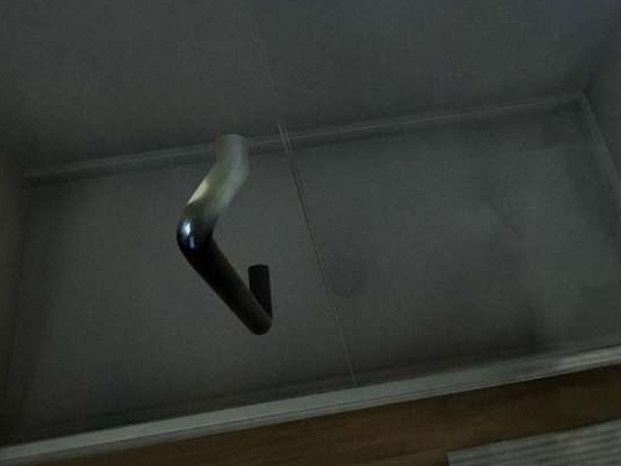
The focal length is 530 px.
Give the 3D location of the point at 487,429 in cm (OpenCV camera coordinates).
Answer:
(42.9, 47.6, 123.5)

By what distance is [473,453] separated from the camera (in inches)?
47.55

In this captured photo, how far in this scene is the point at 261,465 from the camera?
1.277 m

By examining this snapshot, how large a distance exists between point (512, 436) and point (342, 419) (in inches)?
16.03

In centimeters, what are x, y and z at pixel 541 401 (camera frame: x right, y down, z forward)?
(56.9, 41.6, 124.3)

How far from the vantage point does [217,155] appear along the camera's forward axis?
1.034ft

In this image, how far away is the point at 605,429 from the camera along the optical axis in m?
1.186

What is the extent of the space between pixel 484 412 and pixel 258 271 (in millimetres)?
981

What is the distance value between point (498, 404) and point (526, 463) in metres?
0.140

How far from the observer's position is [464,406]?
49.75 inches

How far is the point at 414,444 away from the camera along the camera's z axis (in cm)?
124.5

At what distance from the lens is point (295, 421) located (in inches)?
51.44

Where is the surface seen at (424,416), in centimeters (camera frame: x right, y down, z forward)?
(28.2, 44.7, 126.9)

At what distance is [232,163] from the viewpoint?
308mm

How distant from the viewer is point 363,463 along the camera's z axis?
1246 mm
